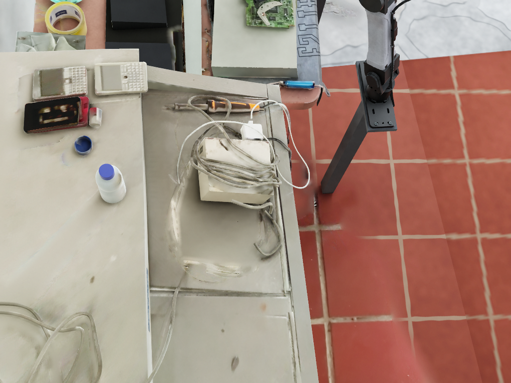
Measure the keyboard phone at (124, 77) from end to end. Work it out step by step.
True span ≈ 11.0 cm
Edge pixels: (94, 79), (147, 77)
Span in pixels = √((147 − 94)² + (79 − 77)²) = 53 px
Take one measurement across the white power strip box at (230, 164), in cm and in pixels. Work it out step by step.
True span ≈ 19.0 cm
Edge pixels: (190, 156), (275, 173)
Span in pixels = √((275 − 190)² + (173 − 156)²) = 87 px
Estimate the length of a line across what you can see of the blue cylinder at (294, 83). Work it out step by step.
True span ≈ 9.4 cm
Edge pixels: (279, 83), (314, 85)
Span in pixels = √((314 − 279)² + (85 − 83)²) = 35 px
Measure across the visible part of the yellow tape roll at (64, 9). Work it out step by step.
True span ≈ 10.3 cm
Edge pixels: (44, 16), (85, 19)
Span in pixels = √((85 − 44)² + (19 − 16)²) = 41 px
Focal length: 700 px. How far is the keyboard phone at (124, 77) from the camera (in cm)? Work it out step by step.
Depth = focal length × true span ÷ span in pixels = 700 × 11.0 ÷ 53 = 145.3 cm
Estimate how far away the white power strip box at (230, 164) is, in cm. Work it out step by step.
Depth = focal length × true span ÷ span in pixels = 700 × 19.0 ÷ 87 = 152.9 cm
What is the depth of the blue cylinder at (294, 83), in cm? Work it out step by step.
Depth = focal length × true span ÷ span in pixels = 700 × 9.4 ÷ 35 = 188.0 cm
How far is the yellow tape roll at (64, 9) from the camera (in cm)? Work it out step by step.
Depth = focal length × true span ÷ span in pixels = 700 × 10.3 ÷ 41 = 175.9 cm
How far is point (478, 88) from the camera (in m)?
2.740
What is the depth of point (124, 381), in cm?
131.0
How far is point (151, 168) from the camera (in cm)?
154.6
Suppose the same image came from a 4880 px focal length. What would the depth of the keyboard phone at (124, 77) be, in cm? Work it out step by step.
Depth = focal length × true span ÷ span in pixels = 4880 × 11.0 ÷ 53 = 1012.8 cm
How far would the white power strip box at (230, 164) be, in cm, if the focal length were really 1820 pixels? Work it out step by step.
Depth = focal length × true span ÷ span in pixels = 1820 × 19.0 ÷ 87 = 397.5 cm
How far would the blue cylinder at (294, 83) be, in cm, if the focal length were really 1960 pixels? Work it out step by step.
Depth = focal length × true span ÷ span in pixels = 1960 × 9.4 ÷ 35 = 526.4 cm
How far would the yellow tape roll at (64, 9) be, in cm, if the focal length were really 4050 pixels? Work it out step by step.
Depth = focal length × true span ÷ span in pixels = 4050 × 10.3 ÷ 41 = 1017.4 cm
